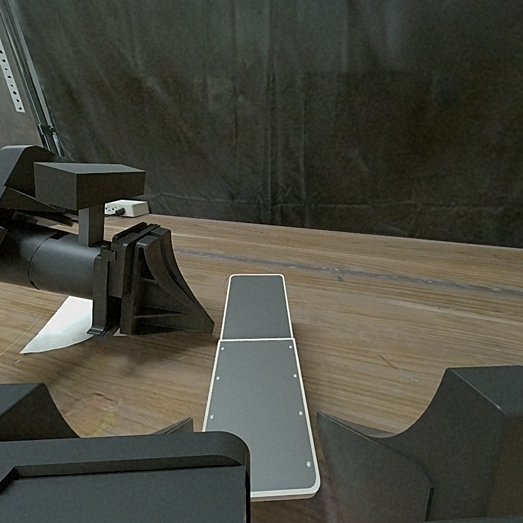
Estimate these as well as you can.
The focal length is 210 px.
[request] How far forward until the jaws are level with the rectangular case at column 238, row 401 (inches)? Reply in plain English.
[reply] Looking down the gripper's axis, the fingertips are behind the rectangular case at column 238, row 401 by 0.3 inches.
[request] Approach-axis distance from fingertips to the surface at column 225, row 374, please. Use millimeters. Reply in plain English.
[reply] Projected onto the approach axis, the distance from the fingertips to the surface at column 225, row 374 comes to 24 millimeters.
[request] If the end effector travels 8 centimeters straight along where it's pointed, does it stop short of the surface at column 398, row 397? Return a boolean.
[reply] false
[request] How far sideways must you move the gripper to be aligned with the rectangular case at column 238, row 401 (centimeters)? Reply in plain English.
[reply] The left-right offset of the rectangular case at column 238, row 401 with respect to the end effector is 1.1 centimeters to the left.
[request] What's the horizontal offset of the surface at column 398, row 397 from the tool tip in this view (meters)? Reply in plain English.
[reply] The off-center distance of the surface at column 398, row 397 from the gripper centerline is 0.130 meters to the right.
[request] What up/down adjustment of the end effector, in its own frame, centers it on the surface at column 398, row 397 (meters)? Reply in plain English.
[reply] The up/down offset of the surface at column 398, row 397 from the tool axis, in the gripper's own frame, is 0.047 meters down.
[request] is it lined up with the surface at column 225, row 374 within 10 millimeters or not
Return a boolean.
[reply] false
